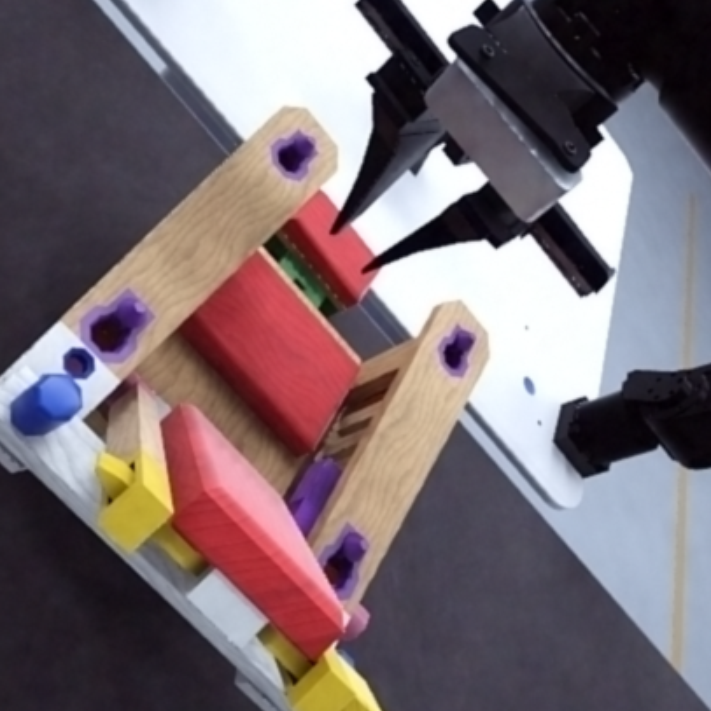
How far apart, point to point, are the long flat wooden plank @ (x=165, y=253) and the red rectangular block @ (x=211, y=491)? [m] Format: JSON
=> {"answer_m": 0.148}
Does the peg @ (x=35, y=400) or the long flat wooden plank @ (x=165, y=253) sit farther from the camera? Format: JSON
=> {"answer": "long flat wooden plank"}
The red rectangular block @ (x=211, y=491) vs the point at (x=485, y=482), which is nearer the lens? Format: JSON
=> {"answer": "red rectangular block @ (x=211, y=491)"}
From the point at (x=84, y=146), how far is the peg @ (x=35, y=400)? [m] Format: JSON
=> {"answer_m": 0.293}
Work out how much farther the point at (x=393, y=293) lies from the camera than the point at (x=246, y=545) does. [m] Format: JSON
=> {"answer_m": 0.420}
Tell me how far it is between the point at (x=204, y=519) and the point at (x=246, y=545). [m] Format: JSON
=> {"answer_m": 0.015}
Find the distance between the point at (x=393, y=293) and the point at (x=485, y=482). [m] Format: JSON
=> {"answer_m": 0.176}
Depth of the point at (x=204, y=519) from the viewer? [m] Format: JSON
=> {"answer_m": 0.233}
